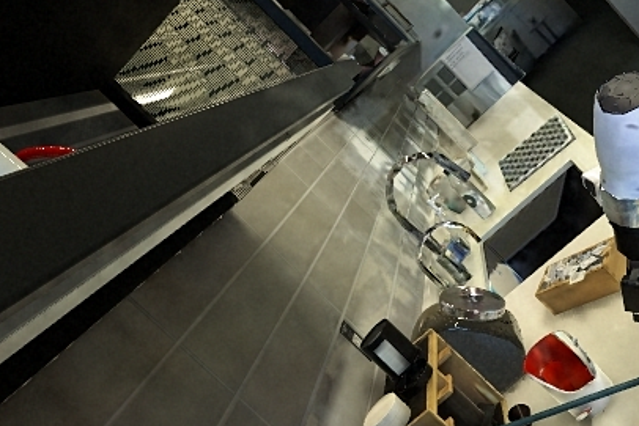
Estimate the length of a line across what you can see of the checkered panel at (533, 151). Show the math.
True span ~ 28.2 cm
Endpoints: (503, 176), (566, 125)
Apparent span = sqrt((566 - 503)**2 + (176 - 125)**2) = 81 px
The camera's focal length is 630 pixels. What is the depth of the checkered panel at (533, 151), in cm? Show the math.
Depth = focal length * true span / apparent span = 630 * 28.2 / 81 = 219.3 cm
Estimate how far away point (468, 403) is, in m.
1.09
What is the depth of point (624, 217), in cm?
79.1
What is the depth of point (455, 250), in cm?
199.1
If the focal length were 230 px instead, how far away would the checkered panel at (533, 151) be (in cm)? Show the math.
Depth = focal length * true span / apparent span = 230 * 28.2 / 81 = 80.1 cm
